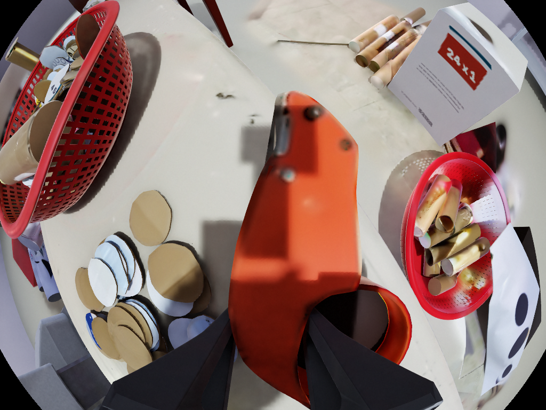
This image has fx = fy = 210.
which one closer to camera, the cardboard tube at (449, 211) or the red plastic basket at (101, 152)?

The red plastic basket, by the look of it.

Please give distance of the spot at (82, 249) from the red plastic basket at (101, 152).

Approximately 13.1cm.

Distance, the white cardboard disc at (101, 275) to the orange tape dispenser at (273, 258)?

Approximately 19.2cm.

